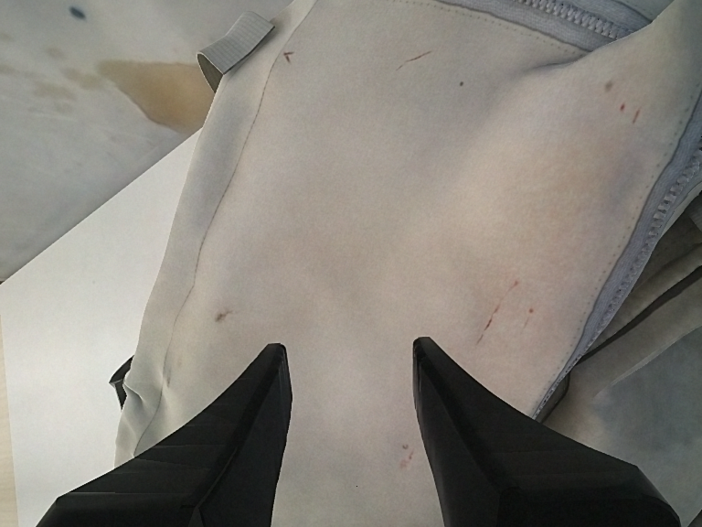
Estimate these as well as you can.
Can you tell me which is farther away, point 636,403 or point 2,104? Answer in a sentence.
Point 2,104 is more distant.
Can you tell me which is farther away, point 666,375 or point 106,80? Answer in a sentence.
Point 106,80 is more distant.
Can you tell me which is farther away, point 651,181 or point 64,164? Answer in a sentence.
Point 64,164 is more distant.
what depth is point 140,98 at
Answer in a sentence.
It's 16.6 inches away.
